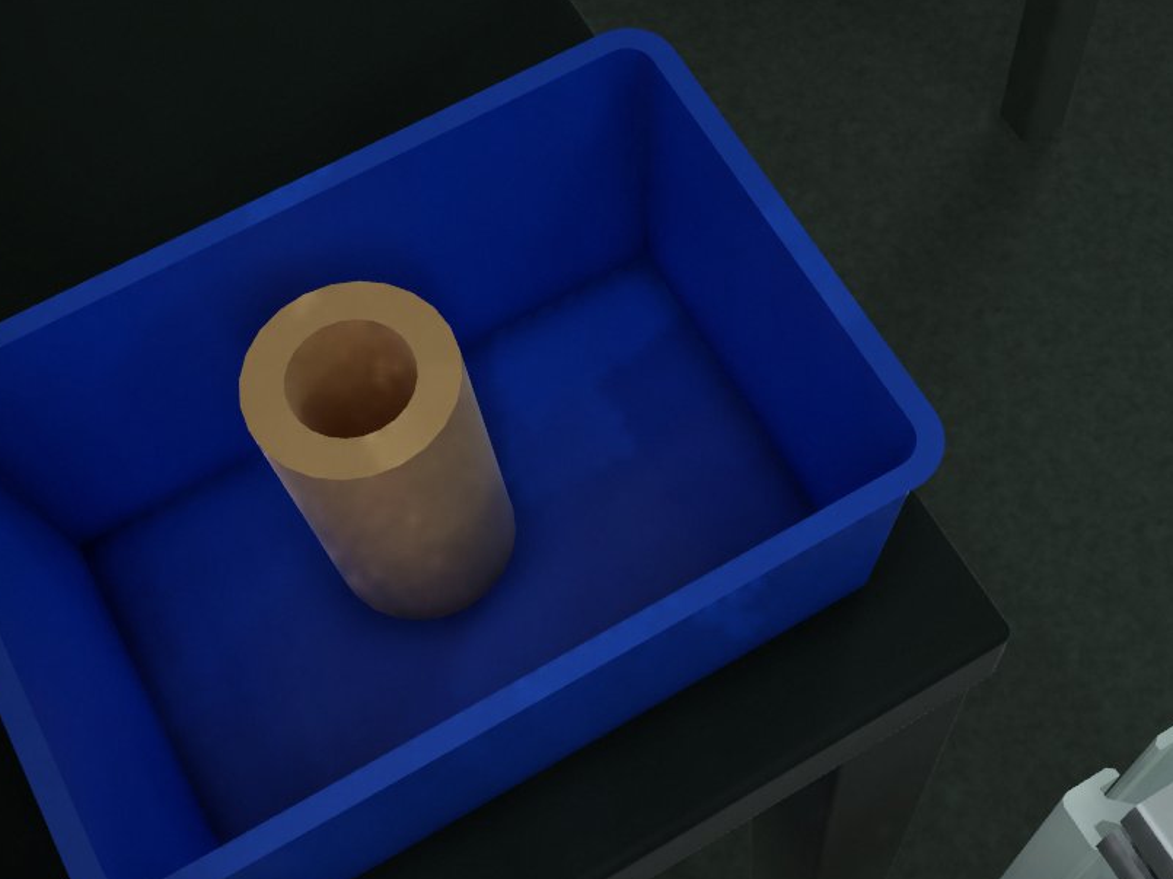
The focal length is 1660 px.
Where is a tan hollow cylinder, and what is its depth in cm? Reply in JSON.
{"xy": [350, 445], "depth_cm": 29.1}
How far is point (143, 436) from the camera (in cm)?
34.8
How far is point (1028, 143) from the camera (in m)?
1.293
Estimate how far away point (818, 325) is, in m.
0.317
